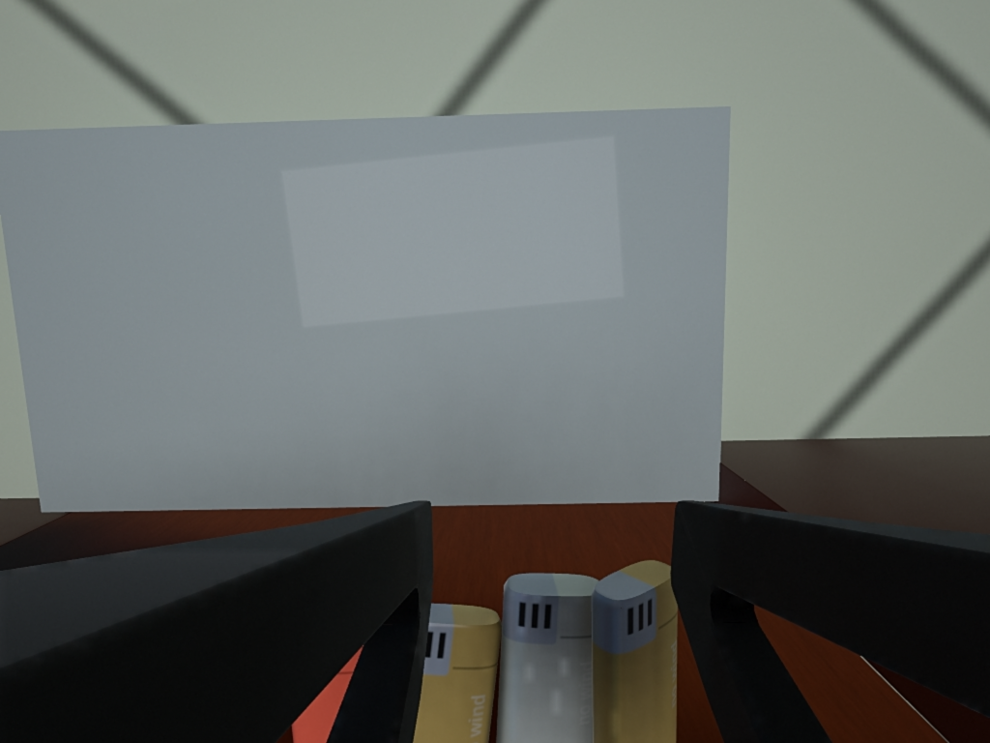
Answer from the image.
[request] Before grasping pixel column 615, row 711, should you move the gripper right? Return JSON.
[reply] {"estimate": true}
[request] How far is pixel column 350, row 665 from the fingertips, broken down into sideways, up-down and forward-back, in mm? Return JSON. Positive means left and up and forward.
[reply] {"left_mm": 44, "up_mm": -52, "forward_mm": 34}
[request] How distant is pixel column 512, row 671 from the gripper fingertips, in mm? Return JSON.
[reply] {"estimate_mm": 63}
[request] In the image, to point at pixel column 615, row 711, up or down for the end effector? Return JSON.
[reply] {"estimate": "down"}
